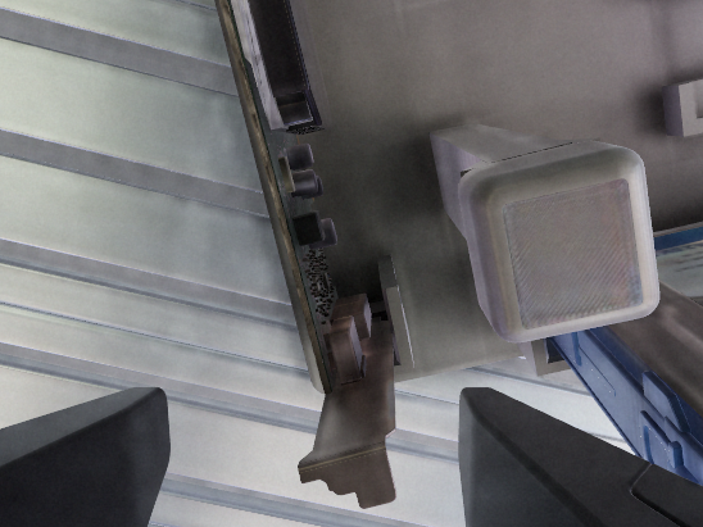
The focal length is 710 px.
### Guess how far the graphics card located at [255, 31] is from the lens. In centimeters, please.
~16.9 centimeters.

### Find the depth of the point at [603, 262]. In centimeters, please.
~11.5 centimeters.

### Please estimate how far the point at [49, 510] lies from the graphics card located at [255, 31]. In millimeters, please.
~128 millimeters.

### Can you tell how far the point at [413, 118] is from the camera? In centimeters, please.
~24.8 centimeters.

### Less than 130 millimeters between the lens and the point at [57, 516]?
Yes.

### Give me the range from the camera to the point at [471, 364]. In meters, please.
~0.268 meters.

